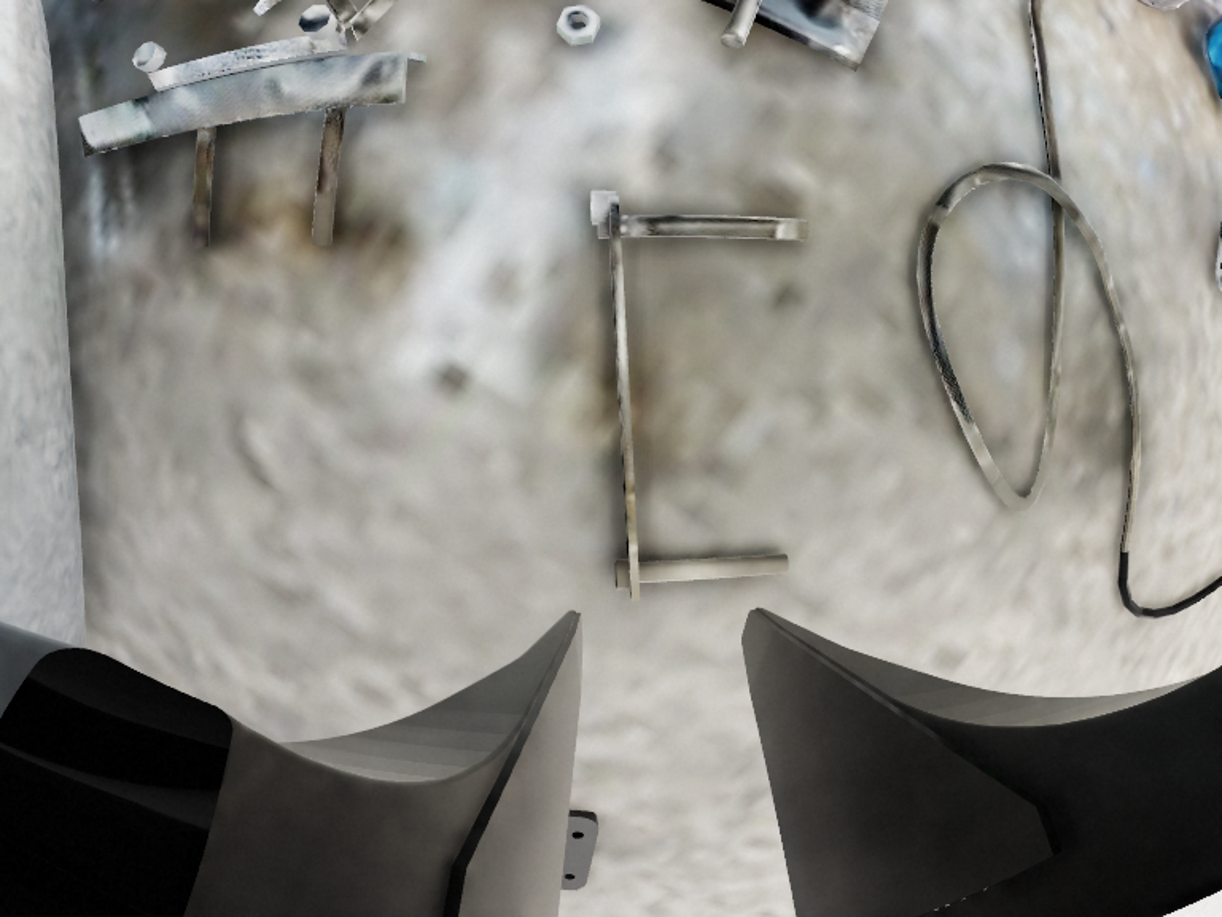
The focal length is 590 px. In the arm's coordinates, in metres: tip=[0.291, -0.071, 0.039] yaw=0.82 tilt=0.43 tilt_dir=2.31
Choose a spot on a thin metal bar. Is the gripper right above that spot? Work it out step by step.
Thin metal bar: at (672, 226)
Spot straight below the gripper: (632, 490)
Gap right in the picture: about 0.012 m
Gap up in the picture: about 0.094 m
Picture right, in the arm's axes = (cos(yaw), sin(yaw)) = (cos(0.82), sin(0.82)) = (0.682, 0.731)
Picture up, in the arm's axes = (-sin(yaw), cos(yaw)) = (-0.731, 0.682)
Move = gap right * picture right + gap up * picture up = 0.012 * (0.682, 0.731) + 0.094 * (-0.731, 0.682) = (-0.061, 0.073) m
New position = tip + move = (0.291, -0.071) + (-0.061, 0.073) = (0.230, 0.002) m
Length of the move = sqrt((-0.061)^2 + 0.073^2) = 0.095 m
Lined up (within 0.02 m)? 0.095 >= 0.02, so no
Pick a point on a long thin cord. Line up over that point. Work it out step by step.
Long thin cord: at (936, 217)
Spot straight below the gripper: (632, 490)
Gap right in the picture: about 0.117 m
Gap up in the picture: about 0.108 m
Picture right, in the arm's axes = (cos(yaw), sin(yaw)) = (cos(0.82), sin(0.82)) = (0.682, 0.731)
Picture up, in the arm's axes = (-sin(yaw), cos(yaw)) = (-0.731, 0.682)
Move = gap right * picture right + gap up * picture up = 0.117 * (0.682, 0.731) + 0.108 * (-0.731, 0.682) = (0.001, 0.159) m
New position = tip + move = (0.291, -0.071) + (0.001, 0.159) = (0.292, 0.088) m
Length of the move = sqrt(0.001^2 + 0.159^2) = 0.159 m
Lined up already (within 0.02 m)? 0.159 >= 0.02, so no
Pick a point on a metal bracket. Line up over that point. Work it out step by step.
Metal bracket: at (180, 104)
Spot straight below the gripper: (632, 490)
Gap right in the picture: about -0.168 m
Gap up in the picture: about 0.155 m
Picture right, in the arm's axes = (cos(yaw), sin(yaw)) = (cos(0.82), sin(0.82)) = (0.682, 0.731)
Picture up, in the arm's axes = (-sin(yaw), cos(yaw)) = (-0.731, 0.682)
Move = gap right * picture right + gap up * picture up = -0.168 * (0.682, 0.731) + 0.155 * (-0.731, 0.682) = (-0.228, -0.017) m
New position = tip + move = (0.291, -0.071) + (-0.228, -0.017) = (0.063, -0.088) m
Length of the move = sqrt((-0.228)^2 + (-0.017)^2) = 0.229 m
Lined up already (within 0.02 m)? 0.229 >= 0.02, so no
